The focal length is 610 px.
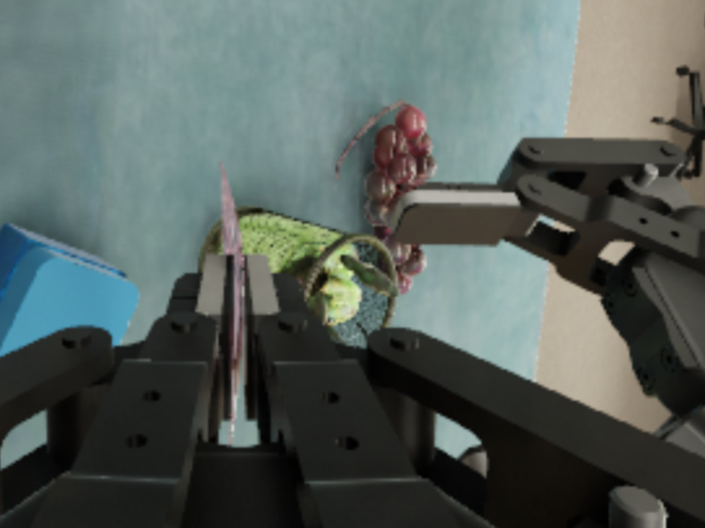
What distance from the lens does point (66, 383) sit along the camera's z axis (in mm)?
94

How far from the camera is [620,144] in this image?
0.796 ft

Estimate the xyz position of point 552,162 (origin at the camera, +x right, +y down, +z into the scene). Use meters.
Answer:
(0.066, -0.039, 0.231)

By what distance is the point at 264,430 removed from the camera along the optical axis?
117 mm

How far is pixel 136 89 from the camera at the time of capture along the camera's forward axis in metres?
0.335

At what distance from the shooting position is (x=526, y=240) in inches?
9.26

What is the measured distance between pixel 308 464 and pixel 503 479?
35 millimetres

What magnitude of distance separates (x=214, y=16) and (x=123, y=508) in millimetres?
361

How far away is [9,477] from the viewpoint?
10.0 cm

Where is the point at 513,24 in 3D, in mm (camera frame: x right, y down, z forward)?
(163, -257, 648)

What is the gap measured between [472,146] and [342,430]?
590mm

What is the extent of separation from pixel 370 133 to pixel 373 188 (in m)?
0.050

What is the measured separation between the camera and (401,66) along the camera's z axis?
524 mm

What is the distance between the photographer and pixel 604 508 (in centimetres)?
8.9
